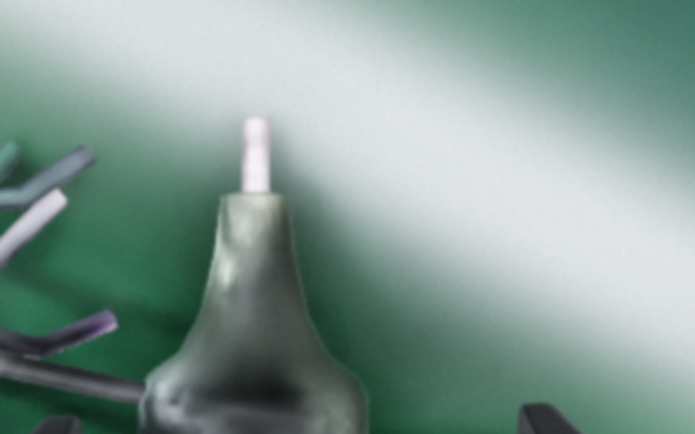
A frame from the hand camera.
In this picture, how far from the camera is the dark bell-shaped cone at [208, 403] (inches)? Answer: Somewhere near 4.6 in.
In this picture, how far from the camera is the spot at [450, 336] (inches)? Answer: Somewhere near 5.6 in.
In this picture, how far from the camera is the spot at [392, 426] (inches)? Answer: Somewhere near 5.8 in.
